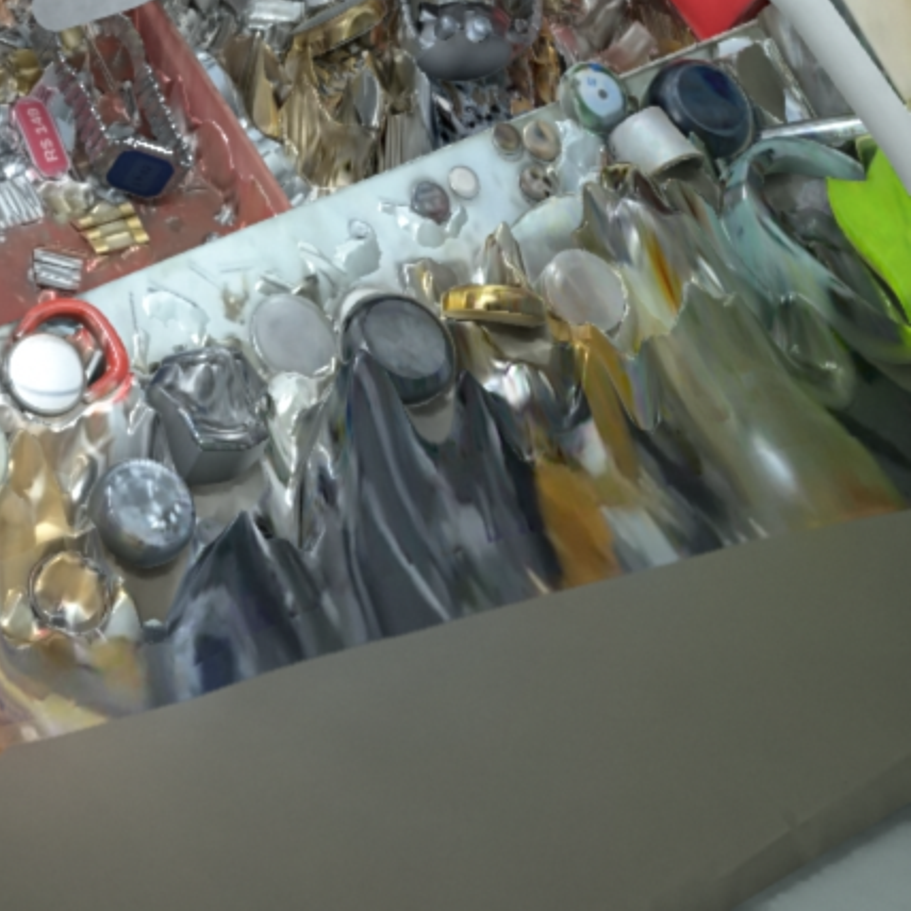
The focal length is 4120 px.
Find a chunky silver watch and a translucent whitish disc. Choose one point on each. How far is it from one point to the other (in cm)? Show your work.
Chunky silver watch: at (443, 45), depth ≈ 188.6 cm
Translucent whitish disc: at (584, 290), depth ≈ 179.6 cm
Difference in the image plane ≈ 12.4 cm
Depth difference = 188.6 - 179.6 = 9.0 cm
Straight-line distance = √(difference in the image plane² + depth difference²) = √(12.4² + 9.0²) = 15.3 cm
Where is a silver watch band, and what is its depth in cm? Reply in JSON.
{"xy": [118, 169], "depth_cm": 180.5}
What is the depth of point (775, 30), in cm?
193.9
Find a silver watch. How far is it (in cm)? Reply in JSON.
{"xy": [203, 401], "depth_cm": 168.2}
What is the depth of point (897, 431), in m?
1.85
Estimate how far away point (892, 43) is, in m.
1.88
